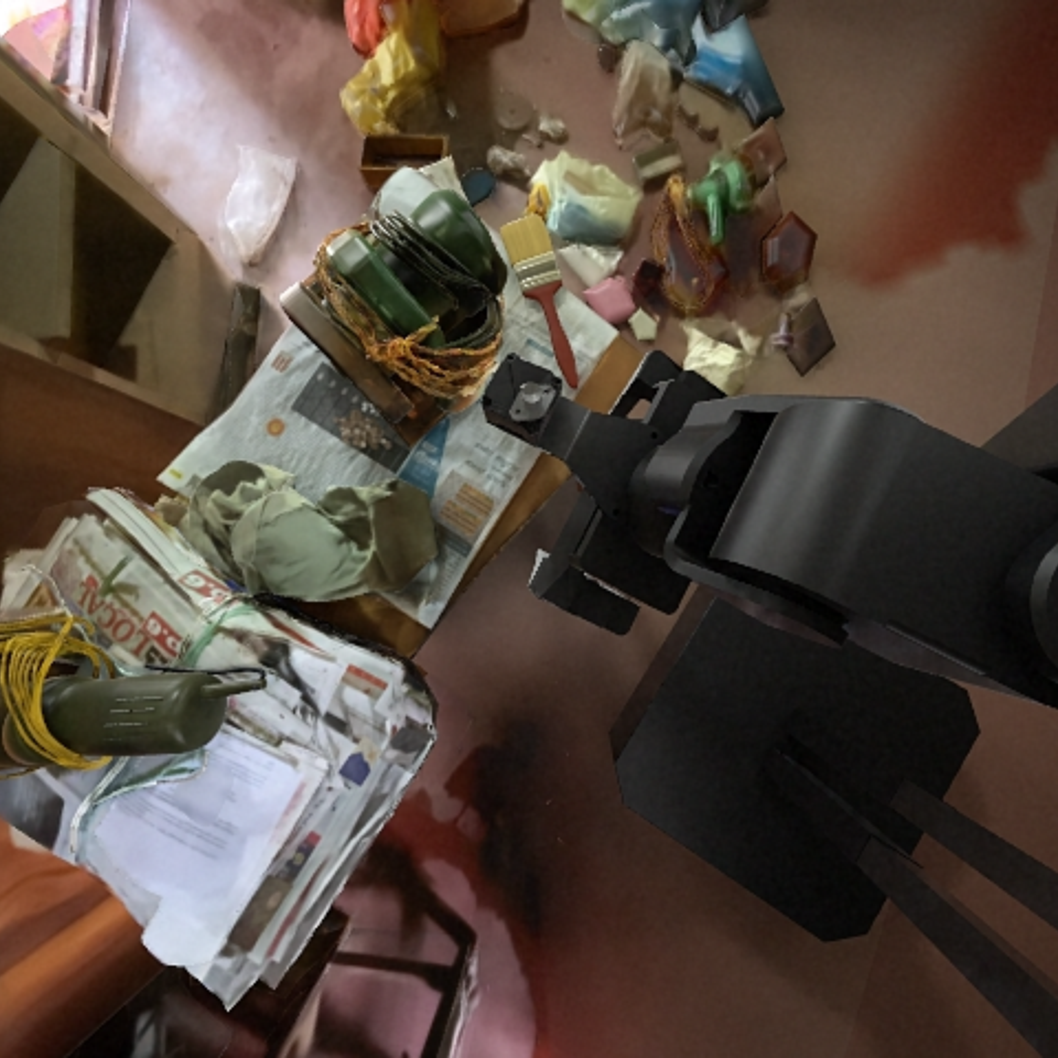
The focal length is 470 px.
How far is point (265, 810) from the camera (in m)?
0.482
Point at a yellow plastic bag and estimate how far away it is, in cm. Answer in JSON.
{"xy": [419, 51], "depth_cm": 143.0}
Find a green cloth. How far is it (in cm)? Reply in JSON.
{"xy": [294, 554], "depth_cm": 51.2}
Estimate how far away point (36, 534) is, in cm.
58.2
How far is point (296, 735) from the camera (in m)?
0.498
